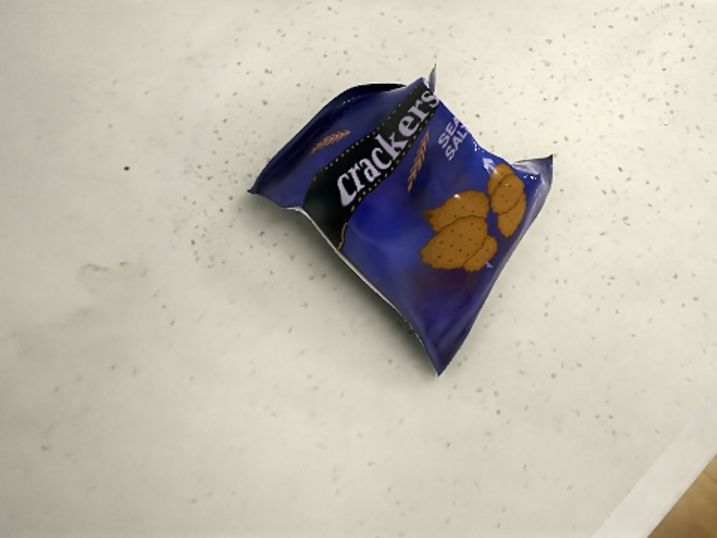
I'd like the distance from the camera to the blue snack bag at [432, 233].
(1) 802 millimetres
(2) 473 millimetres
Answer:
(2) 473 millimetres
Tell me by how much the spot at [60, 97] is farther from the camera than the spot at [405, 127].
(1) 88 millimetres
(2) 43 millimetres
(3) 21 millimetres
Answer:
(1) 88 millimetres
From the camera, how far is the spot at [468, 458]?
(1) 240 millimetres
(2) 344 millimetres
(3) 495 millimetres
Answer:
(3) 495 millimetres
I want to know how far the spot at [565, 260] is from the camera.
(1) 529 millimetres
(2) 265 millimetres
Answer:
(1) 529 millimetres
What's the z-distance of the spot at [111, 177] from the camera?
(1) 1047 millimetres
(2) 550 millimetres
Answer:
(2) 550 millimetres
How much is the distance from the spot at [565, 260] to the blue snack bag at [432, 233]?
(1) 95 millimetres
(2) 151 millimetres
Answer:
(1) 95 millimetres
